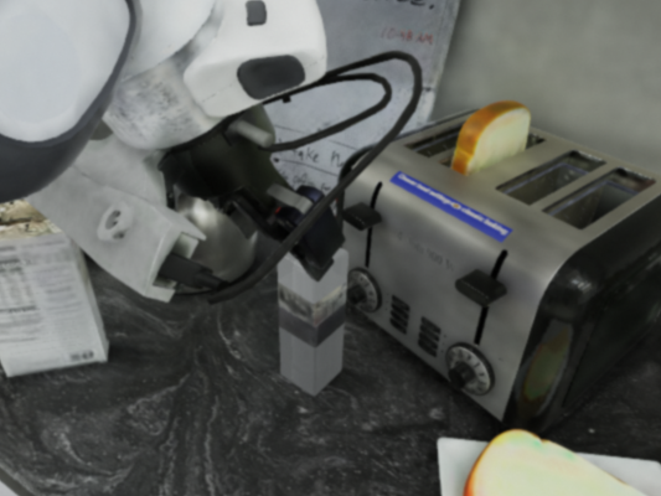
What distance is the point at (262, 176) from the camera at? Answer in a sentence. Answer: That's 33.8cm.
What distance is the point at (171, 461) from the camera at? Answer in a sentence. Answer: That's 48.2cm.
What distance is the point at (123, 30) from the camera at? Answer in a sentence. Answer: That's 20.0cm.
